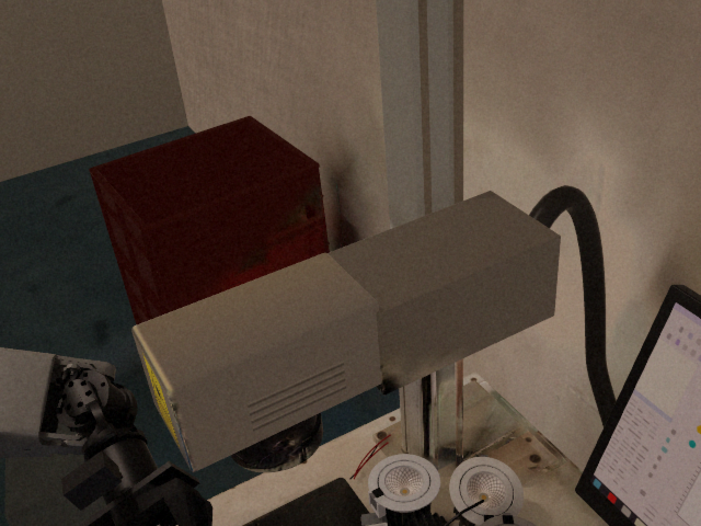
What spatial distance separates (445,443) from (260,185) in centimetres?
125.7

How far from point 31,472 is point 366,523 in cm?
103.3

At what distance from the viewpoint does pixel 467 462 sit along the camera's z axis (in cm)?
99.4

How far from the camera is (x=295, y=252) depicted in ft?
7.731

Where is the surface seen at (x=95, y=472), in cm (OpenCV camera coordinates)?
(-21.6, 17.8, 69.8)

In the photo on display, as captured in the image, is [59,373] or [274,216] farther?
[274,216]

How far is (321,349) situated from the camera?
68.1cm

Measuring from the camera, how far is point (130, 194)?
7.950 ft

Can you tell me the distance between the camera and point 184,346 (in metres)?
0.664

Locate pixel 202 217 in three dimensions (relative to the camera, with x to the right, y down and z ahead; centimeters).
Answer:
(-38.4, -11.8, 213.1)

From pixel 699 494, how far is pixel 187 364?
50.8cm

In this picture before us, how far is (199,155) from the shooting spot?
249.2cm

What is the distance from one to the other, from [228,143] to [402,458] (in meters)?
1.678

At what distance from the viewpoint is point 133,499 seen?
759 mm

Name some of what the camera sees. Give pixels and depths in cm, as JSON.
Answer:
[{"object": "grey column", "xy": [399, 86], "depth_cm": 78.4}]

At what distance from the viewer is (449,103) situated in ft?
2.606

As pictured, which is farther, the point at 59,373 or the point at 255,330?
the point at 59,373

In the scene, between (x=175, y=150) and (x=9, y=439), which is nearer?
(x=9, y=439)
